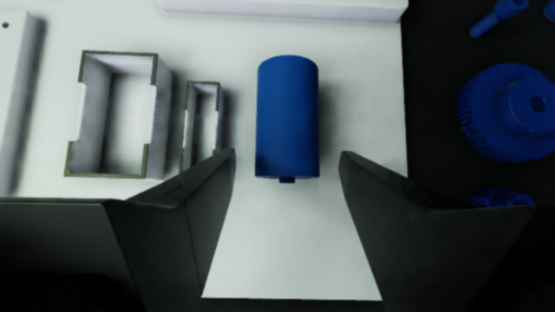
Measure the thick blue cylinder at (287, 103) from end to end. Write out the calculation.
Actual span ≈ 6.2 cm
Endpoints: (287, 54), (287, 183)
Apparent span = 183 − 54 = 129 px
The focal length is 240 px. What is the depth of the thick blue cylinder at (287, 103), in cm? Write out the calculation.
Depth = focal length × actual span / apparent span = 240 × 6.2 / 129 = 11.5 cm
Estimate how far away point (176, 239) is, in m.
0.055
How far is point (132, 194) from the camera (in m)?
0.134
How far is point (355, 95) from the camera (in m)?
0.146
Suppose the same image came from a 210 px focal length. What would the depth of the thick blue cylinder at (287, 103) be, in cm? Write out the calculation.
Depth = focal length × actual span / apparent span = 210 × 6.2 / 129 = 10.1 cm
